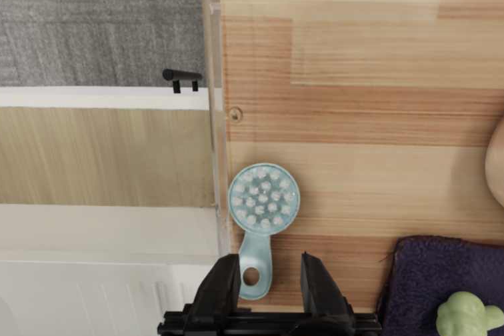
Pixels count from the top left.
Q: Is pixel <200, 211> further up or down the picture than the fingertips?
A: up
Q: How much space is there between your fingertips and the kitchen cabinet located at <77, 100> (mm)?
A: 252
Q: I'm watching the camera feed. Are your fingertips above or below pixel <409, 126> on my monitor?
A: below
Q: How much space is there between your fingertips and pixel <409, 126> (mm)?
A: 115
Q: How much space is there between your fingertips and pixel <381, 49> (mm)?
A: 134
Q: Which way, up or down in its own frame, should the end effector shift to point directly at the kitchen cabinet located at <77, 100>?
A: up
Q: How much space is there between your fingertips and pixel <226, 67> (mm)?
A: 117
